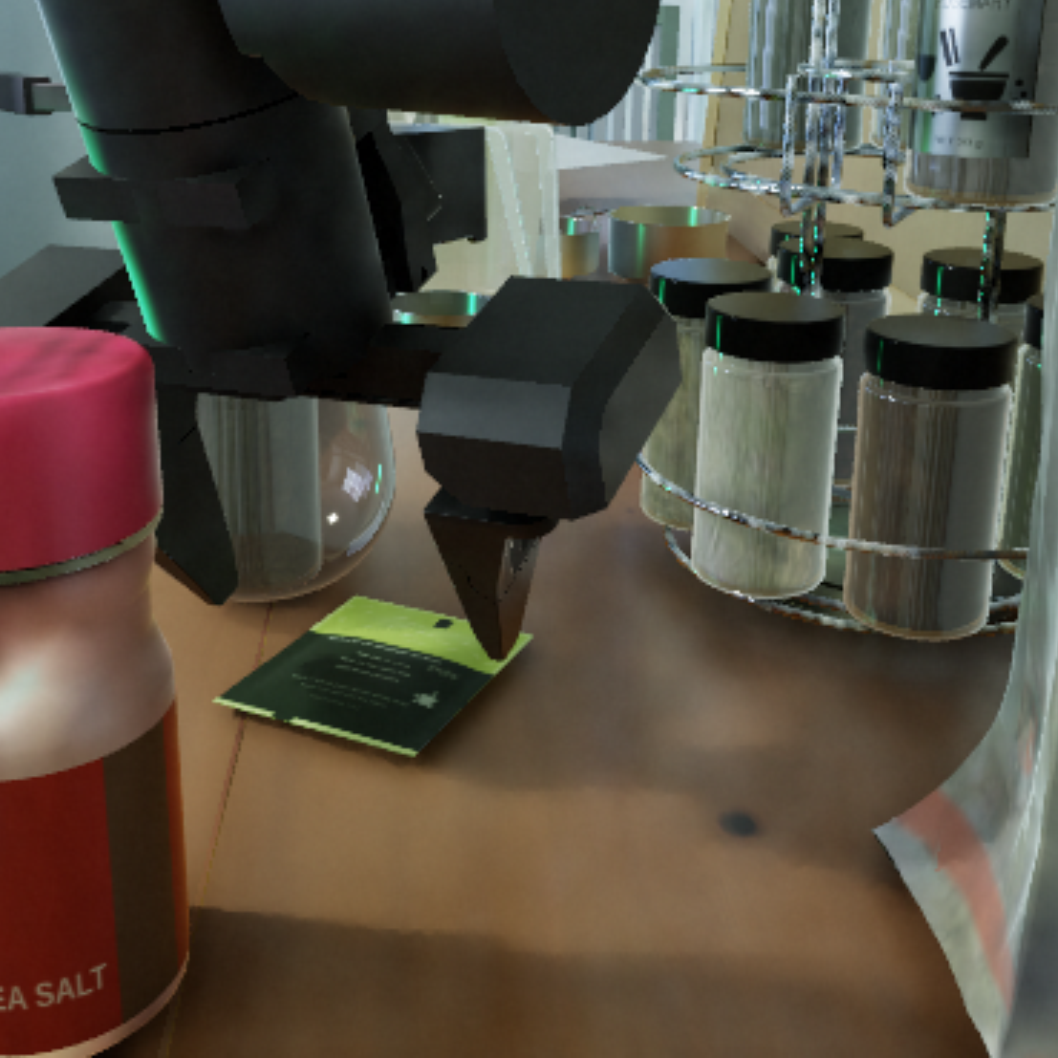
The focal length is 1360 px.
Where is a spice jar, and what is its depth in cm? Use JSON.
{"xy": [758, 405], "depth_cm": 40.8}
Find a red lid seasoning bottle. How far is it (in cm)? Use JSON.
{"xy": [75, 832], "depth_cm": 24.5}
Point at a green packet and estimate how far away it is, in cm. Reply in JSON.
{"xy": [339, 675], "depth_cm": 39.3}
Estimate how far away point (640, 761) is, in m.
0.36
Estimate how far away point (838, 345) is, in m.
0.41
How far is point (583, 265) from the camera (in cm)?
93.5
